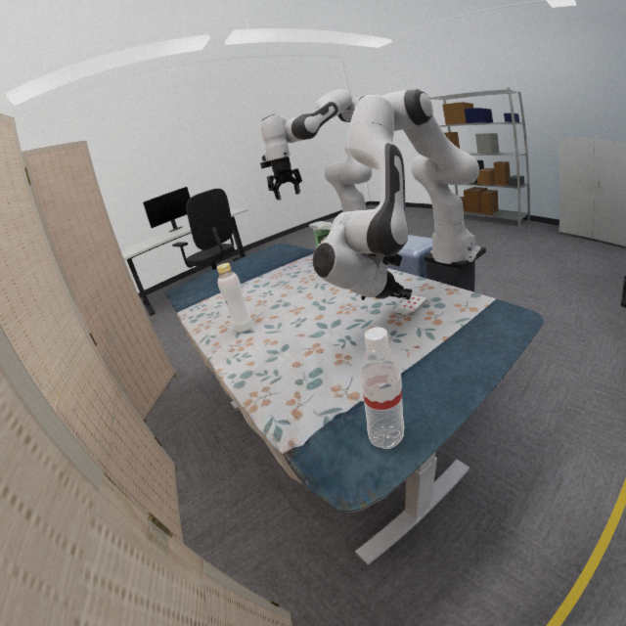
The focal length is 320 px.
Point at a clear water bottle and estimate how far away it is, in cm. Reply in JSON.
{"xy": [379, 373], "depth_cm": 42.4}
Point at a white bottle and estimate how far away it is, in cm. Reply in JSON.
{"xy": [240, 323], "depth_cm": 95.1}
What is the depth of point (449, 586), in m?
0.73
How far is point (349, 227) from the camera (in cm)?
65.8
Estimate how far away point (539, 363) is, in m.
1.51
